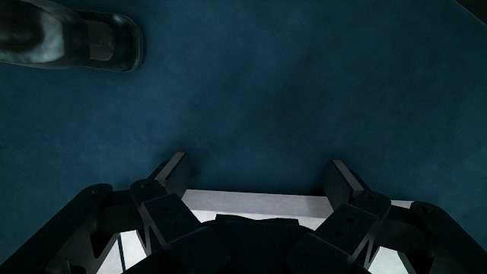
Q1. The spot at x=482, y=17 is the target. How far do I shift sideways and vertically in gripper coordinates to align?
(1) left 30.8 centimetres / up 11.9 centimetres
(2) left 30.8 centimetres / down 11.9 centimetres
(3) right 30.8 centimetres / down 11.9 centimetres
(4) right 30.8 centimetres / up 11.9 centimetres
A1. (4)

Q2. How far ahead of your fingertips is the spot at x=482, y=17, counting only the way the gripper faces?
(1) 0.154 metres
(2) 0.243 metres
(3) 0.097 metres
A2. (2)

